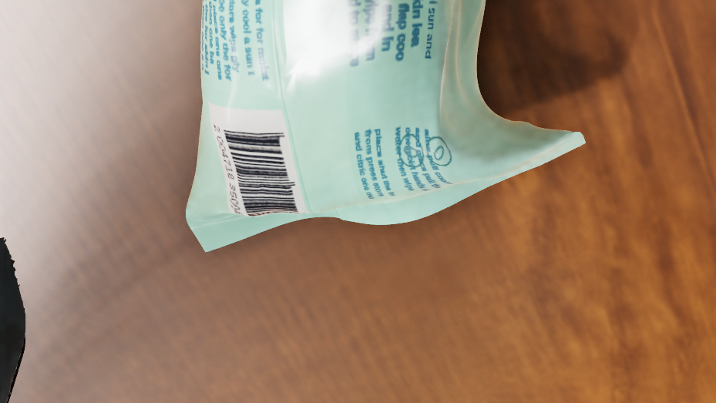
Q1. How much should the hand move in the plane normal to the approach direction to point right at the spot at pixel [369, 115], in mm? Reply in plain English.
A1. In the end effector's frame, pointing the fingers straight at the spot at pixel [369, 115] calls for a shift of 5 millimeters left and 11 millimeters down.

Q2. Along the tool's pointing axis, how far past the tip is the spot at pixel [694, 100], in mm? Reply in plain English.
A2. Ignoring sideways offset, the spot at pixel [694, 100] is ahead of the fingertips along the approach axis by 111 millimeters.

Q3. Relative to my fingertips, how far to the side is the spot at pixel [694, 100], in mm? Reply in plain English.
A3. The TCP must translate sideways to align with the spot at pixel [694, 100], by 67 millimeters right.

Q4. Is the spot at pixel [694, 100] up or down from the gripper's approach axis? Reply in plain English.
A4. For pointing at the spot at pixel [694, 100], the required vertical shift in the end effector's frame is down.

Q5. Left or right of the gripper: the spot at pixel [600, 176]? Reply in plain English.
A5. The side of the gripper that the spot at pixel [600, 176] is on is the right.

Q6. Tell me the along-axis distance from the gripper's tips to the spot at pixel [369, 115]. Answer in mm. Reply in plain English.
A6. The along-axis distance from the fingertips to the spot at pixel [369, 115] works out to 65 millimeters.

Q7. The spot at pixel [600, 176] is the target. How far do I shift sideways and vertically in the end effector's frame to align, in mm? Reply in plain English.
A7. Aligning the claw with the spot at pixel [600, 176] in gripper coordinates takes 48 millimeters right and 48 millimeters down.

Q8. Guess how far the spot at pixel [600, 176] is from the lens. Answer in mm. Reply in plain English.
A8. In this image, the depth of the spot at pixel [600, 176] is roughly 215 millimeters.

